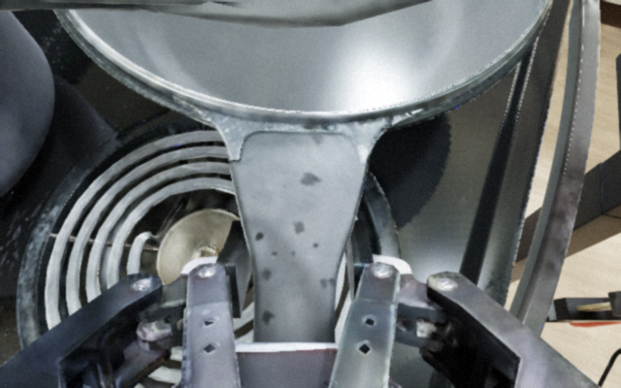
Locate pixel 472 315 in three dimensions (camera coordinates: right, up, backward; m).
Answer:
(0.042, -0.032, -0.106)

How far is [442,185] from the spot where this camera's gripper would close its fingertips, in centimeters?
14.0

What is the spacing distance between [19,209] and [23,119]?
6.6 centimetres

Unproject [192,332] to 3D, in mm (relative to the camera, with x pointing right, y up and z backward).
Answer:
(-27, -32, -95)

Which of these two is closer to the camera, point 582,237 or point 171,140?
point 171,140

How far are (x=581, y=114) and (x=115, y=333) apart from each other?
400mm

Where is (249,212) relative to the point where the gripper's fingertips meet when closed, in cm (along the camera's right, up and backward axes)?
(-1.7, 1.2, 2.3)

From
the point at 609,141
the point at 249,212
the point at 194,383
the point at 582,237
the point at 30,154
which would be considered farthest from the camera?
the point at 609,141

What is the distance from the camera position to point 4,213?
0.27m

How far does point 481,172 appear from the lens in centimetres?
27.7

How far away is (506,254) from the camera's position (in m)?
0.25

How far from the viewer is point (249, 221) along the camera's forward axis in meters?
0.15

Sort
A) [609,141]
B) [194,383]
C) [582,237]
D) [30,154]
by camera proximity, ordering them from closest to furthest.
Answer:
[194,383]
[30,154]
[582,237]
[609,141]

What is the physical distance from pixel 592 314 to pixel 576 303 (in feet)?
0.05

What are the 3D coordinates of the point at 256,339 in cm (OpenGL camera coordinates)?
(-1.6, -4.4, -12.3)

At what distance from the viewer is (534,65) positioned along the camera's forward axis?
0.30 meters

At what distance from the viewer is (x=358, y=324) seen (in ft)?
0.32

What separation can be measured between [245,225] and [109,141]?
0.613ft

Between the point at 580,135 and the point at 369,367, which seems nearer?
the point at 369,367

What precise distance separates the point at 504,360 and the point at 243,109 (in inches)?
4.78

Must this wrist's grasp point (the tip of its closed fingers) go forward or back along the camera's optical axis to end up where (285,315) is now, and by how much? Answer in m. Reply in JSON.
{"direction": "back", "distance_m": 0.048}

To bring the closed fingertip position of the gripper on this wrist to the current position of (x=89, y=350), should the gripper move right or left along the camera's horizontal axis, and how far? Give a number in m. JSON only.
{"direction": "left", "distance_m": 0.049}

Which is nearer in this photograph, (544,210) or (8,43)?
(8,43)

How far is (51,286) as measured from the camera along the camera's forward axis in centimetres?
23.8

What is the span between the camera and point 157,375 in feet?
0.72

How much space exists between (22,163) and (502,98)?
1.061ft

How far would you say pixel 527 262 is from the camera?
1.089 feet
